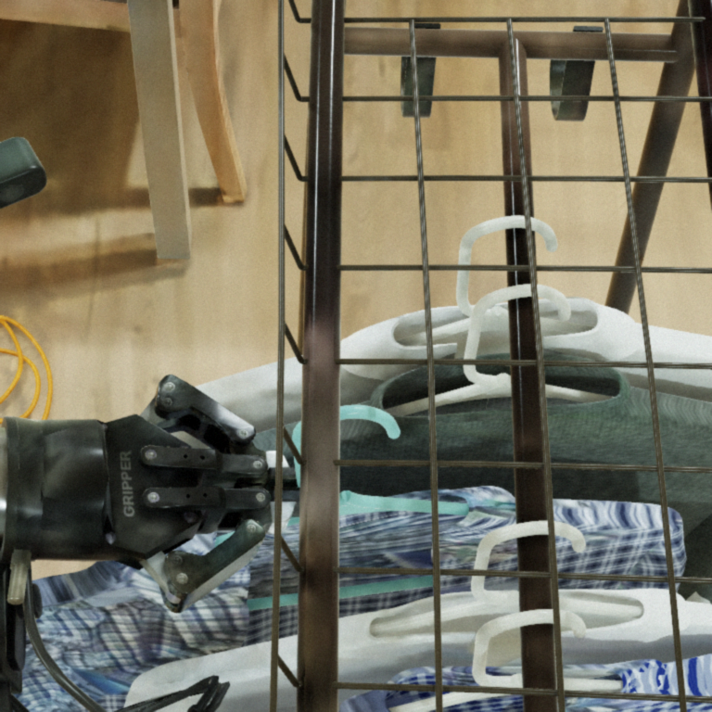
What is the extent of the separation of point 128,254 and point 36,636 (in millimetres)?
1827

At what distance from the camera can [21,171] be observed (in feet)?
3.834

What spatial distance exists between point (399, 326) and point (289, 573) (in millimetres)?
170

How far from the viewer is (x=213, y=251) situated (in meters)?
2.627

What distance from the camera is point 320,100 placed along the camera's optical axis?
0.881 m

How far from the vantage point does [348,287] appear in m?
2.602

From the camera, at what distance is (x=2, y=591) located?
88.5 cm

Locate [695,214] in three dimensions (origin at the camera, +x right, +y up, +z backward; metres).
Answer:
(0.544, 0.226, -2.688)

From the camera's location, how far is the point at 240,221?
2.657 m

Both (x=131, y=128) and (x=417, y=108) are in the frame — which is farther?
(x=131, y=128)

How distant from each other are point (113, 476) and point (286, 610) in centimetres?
27.2

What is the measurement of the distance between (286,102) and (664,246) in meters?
0.660

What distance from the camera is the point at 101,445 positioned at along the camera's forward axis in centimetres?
85.1

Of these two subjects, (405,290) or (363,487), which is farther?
(405,290)

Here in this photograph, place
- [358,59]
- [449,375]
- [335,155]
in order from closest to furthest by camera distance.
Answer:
[335,155] < [449,375] < [358,59]

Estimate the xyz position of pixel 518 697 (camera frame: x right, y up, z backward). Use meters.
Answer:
(0.093, -0.195, -0.958)

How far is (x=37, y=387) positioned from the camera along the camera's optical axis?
98.11 inches

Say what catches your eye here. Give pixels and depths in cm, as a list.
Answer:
- white hanger (495, 388): 98.3 cm
- teal plastic hanger (349, 503): 91.9 cm
- clothes rack (502, 44): 98.5 cm
- chair (205, 50): 235.6 cm
